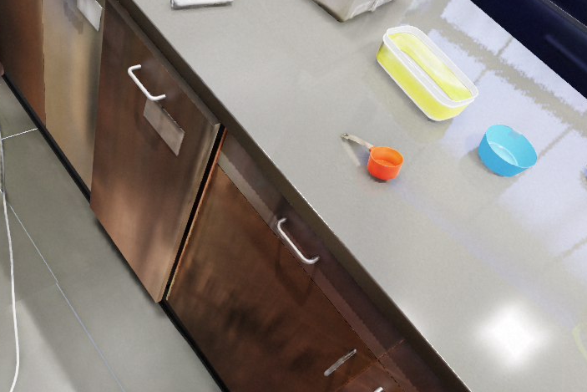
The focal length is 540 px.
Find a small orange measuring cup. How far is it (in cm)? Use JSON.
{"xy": [384, 167], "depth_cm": 97.3}
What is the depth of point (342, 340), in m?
1.03
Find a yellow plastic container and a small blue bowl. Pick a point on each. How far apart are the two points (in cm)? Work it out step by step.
Yellow plastic container: at (405, 45), depth ≈ 125.5 cm
Small blue bowl: at (504, 141), depth ≈ 117.0 cm
Gap in the image plane ≈ 30.5 cm
Depth gap = 125.5 - 117.0 = 8.5 cm
Distance = sqrt(gap in the image plane^2 + depth gap^2) = sqrt(30.5^2 + 8.5^2) = 31.7 cm
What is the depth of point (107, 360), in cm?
158.6
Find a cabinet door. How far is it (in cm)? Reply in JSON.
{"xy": [163, 133], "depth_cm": 118.4}
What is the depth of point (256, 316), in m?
1.26
